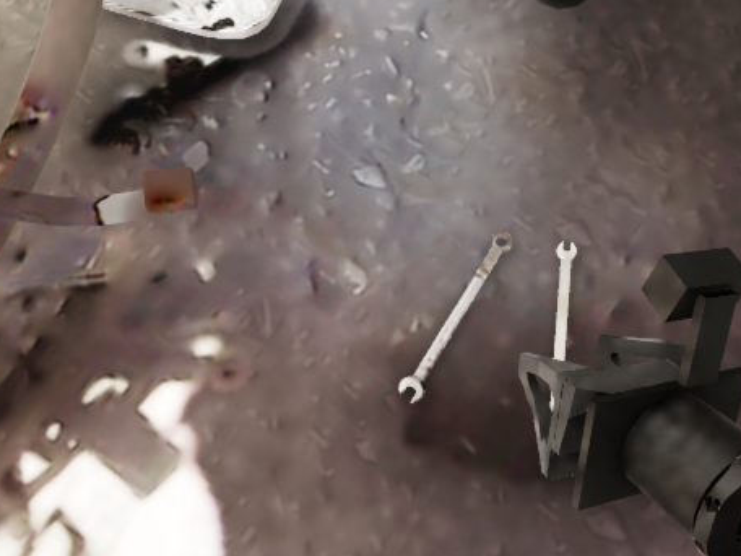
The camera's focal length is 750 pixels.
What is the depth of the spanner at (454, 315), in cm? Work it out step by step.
True size ≈ 14.6 cm
Edge pixels: (412, 387), (504, 232)
Size in pixels = √((504 − 412)² + (387 − 232)²) = 180 px
Distance = focal length × true size ÷ size in pixels = 750 × 14.6 ÷ 180 = 60.8 cm
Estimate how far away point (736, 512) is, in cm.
33.5
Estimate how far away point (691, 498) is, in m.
0.34
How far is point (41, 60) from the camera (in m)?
0.37
